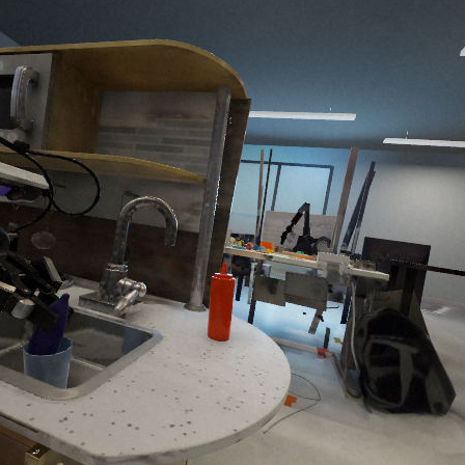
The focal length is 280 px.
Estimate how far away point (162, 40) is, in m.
0.41
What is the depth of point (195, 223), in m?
0.54
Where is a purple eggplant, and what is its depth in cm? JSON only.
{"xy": [37, 348], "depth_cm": 29.8}
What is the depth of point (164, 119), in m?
0.56
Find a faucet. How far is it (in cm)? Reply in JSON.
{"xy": [121, 230], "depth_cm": 45.4}
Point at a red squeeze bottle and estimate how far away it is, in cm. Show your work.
Location: (226, 289)
Edges: (217, 341), (224, 262)
Size in pixels = sqrt((224 - 217)**2 + (341 - 262)**2) = 79 px
True size ~ 11.2 cm
Distance from the camera = focal length * true size / size in pixels = 280 * 11.2 / 79 = 39.7 cm
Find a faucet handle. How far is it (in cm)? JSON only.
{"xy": [121, 304], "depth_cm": 40.3}
